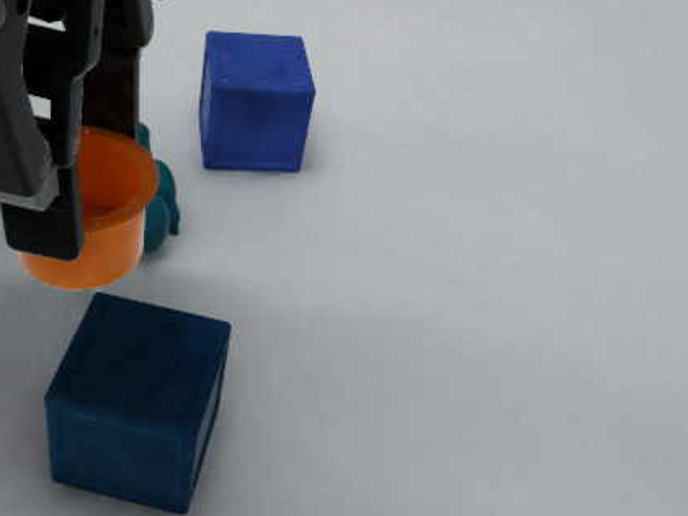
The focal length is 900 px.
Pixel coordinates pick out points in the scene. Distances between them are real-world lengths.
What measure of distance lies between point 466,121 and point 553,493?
259 millimetres

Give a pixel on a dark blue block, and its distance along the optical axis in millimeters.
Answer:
[154, 397], 304 millimeters

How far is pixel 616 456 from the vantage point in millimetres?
394

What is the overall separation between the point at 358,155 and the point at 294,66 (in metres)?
0.070

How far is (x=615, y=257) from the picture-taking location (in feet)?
1.611

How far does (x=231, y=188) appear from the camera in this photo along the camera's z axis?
0.475 metres

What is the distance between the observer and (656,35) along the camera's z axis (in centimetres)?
68.5

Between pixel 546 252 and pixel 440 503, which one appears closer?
pixel 440 503

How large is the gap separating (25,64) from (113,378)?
125 mm

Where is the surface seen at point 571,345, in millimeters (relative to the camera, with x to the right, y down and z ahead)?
(107, 42, 437)

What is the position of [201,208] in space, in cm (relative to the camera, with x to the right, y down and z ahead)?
(-7.4, -2.6, 46.0)

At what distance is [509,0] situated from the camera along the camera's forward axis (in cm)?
68.7

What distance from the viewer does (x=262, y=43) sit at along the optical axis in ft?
1.585

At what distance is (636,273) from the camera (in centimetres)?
48.5

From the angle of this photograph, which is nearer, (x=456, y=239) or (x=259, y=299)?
(x=259, y=299)

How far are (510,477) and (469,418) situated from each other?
0.031 m

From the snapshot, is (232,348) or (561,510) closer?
(561,510)

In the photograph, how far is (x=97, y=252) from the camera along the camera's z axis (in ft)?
0.884
